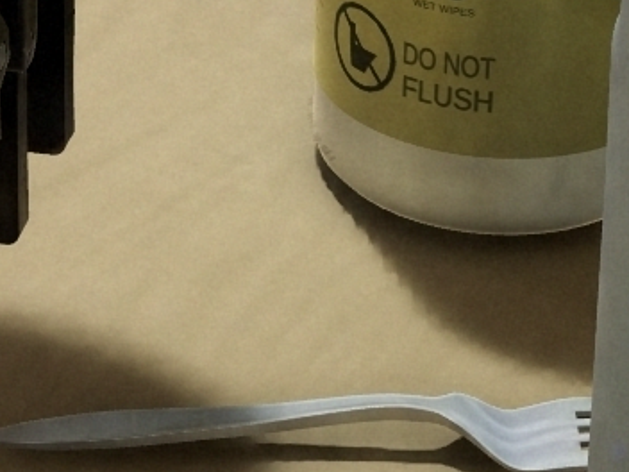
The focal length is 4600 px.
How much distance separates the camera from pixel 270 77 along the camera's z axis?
1100mm

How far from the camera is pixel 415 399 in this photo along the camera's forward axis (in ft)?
3.155

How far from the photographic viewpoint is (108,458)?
96.0cm

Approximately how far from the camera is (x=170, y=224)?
40.99 inches

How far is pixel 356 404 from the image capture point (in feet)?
3.151

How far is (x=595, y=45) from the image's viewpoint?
1014 mm

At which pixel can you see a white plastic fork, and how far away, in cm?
(528, 446), 96.5 cm

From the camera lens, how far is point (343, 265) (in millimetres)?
1028

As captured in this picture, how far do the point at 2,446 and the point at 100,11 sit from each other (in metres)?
0.193

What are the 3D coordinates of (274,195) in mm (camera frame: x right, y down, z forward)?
(-9, -9, 1053)

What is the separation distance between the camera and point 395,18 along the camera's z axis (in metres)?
1.015

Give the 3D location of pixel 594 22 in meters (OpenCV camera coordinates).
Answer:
(0.061, -0.047, 1.010)

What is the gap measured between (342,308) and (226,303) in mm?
26
